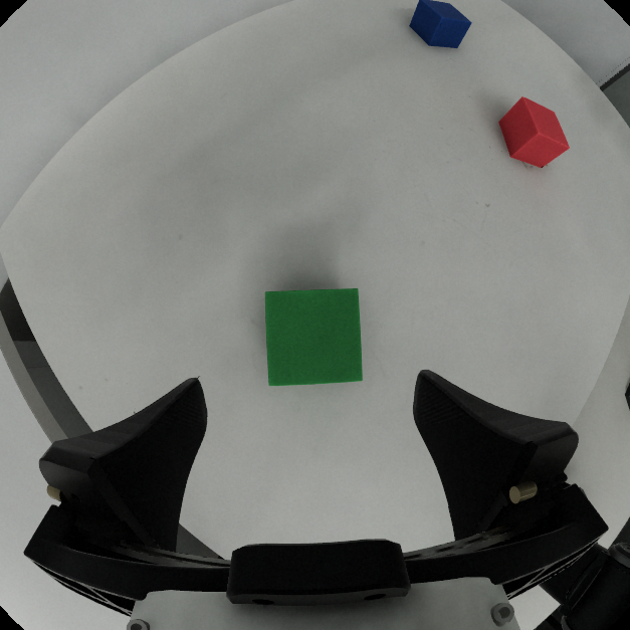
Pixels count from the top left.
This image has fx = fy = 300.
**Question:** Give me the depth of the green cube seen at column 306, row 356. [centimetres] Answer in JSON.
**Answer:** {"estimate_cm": 15.3}

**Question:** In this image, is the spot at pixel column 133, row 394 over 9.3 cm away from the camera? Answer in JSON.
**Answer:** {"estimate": true}

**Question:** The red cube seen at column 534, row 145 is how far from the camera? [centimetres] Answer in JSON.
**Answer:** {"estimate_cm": 19.8}

